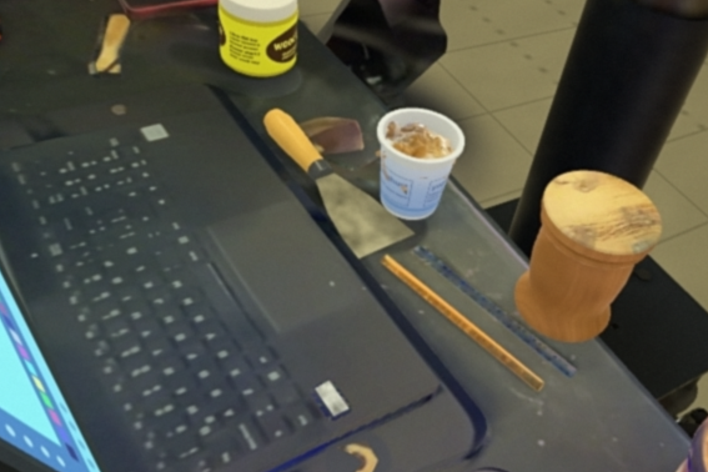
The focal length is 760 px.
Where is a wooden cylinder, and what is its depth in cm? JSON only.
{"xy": [567, 245], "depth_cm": 55.2}
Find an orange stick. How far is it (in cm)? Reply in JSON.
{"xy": [387, 260], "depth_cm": 64.0}
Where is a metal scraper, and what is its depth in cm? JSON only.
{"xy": [357, 220], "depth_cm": 66.9}
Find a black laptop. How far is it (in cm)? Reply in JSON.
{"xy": [215, 316], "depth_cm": 55.0}
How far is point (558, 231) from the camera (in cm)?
55.2
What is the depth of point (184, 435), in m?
0.486
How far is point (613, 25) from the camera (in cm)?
85.0
